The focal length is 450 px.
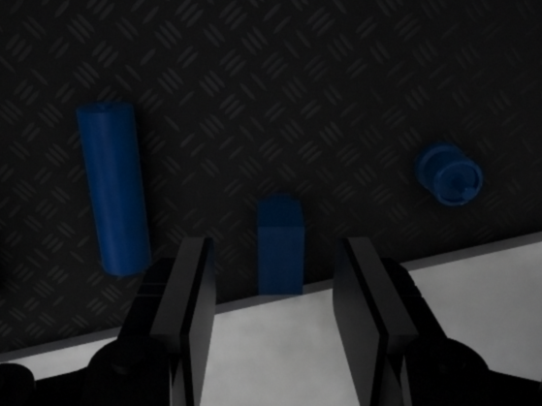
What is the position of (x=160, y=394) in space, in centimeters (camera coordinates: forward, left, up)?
(6.2, 1.5, -2.6)

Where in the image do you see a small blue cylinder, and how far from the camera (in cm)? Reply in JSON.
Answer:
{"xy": [446, 167], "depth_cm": 12.2}

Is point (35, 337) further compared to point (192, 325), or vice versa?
point (35, 337)

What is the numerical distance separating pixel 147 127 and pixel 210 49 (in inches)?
1.15

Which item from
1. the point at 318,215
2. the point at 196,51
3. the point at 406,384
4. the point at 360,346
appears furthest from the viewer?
the point at 318,215

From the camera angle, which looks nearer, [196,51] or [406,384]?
[406,384]

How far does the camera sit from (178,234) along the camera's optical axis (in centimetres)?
14.6

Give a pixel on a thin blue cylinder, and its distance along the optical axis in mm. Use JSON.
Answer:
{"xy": [108, 192], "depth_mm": 122}

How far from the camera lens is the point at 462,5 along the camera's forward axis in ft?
0.395

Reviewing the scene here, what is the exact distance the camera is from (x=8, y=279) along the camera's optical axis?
0.495 feet

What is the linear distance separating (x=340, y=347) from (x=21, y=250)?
11.3cm

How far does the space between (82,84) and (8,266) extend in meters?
0.070

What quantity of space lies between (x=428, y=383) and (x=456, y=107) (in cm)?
9.1

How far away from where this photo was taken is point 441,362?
6.6 centimetres

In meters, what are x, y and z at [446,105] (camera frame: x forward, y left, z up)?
(0.131, -0.051, 0.028)

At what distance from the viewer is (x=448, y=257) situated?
0.484ft

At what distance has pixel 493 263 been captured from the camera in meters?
0.146

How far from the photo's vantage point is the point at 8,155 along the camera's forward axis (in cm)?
13.3

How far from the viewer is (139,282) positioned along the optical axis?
0.501 feet
